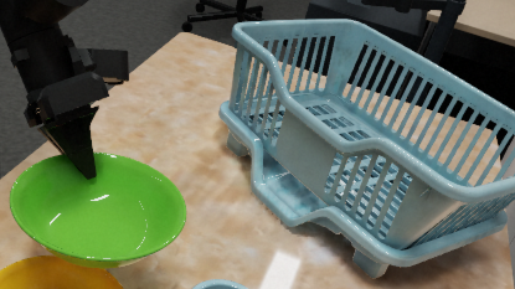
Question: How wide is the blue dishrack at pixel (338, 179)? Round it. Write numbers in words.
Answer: eighteen inches

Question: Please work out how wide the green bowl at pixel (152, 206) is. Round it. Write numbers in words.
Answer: seven inches

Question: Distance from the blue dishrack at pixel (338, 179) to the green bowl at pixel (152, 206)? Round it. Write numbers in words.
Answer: ten inches

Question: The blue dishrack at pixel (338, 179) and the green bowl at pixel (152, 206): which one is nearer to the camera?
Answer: the green bowl

